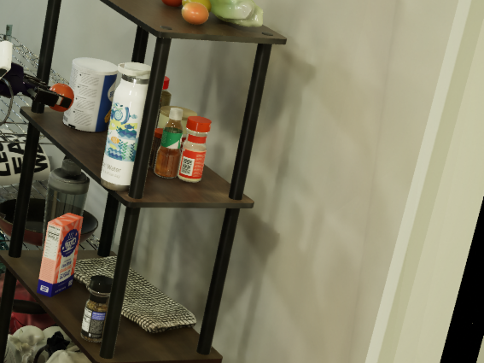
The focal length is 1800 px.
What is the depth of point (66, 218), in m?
3.927
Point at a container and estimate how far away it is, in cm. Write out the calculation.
Location: (102, 88)
Edges: (84, 132), (94, 74)
Apparent size = √((94 − 84)² + (132 − 74)²) = 59 px
Actual size ≈ 13.3 cm
Distance from the camera = focal length × actual size / apparent size = 1800 × 13.3 / 59 = 405.8 cm
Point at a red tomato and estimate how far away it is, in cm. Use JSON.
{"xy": [65, 90], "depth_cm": 379.7}
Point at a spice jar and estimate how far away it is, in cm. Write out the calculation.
Location: (191, 166)
Edges: (188, 181), (200, 116)
Apparent size = √((200 − 188)² + (181 − 116)²) = 66 px
Actual size ≈ 13.7 cm
Distance from the camera = focal length × actual size / apparent size = 1800 × 13.7 / 66 = 373.6 cm
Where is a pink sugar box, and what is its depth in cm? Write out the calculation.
Location: (60, 254)
Edges: (52, 296), (66, 213)
Apparent size = √((66 − 52)² + (296 − 213)²) = 84 px
Actual size ≈ 18.3 cm
Distance from the camera = focal length × actual size / apparent size = 1800 × 18.3 / 84 = 392.1 cm
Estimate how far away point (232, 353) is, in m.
3.960
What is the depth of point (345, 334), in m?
3.565
